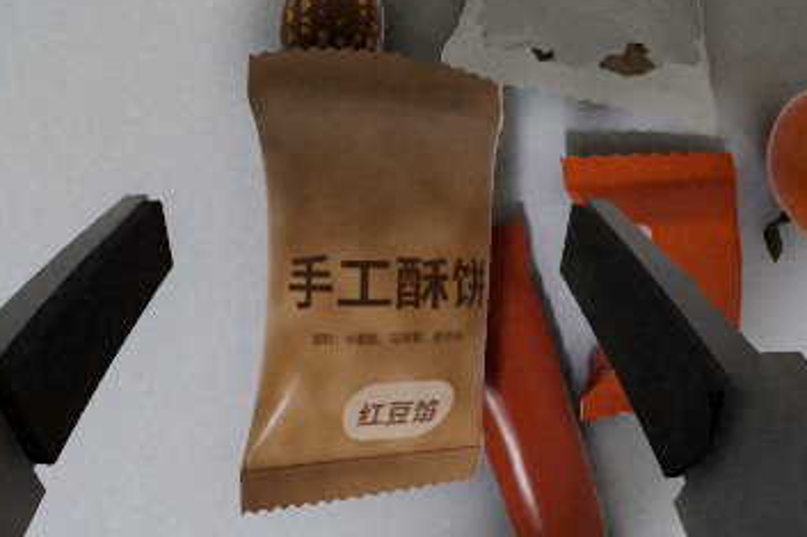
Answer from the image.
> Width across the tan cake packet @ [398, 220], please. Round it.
0.04 m
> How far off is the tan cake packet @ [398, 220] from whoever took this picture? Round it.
0.08 m
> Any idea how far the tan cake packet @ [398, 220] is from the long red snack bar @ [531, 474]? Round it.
0.08 m
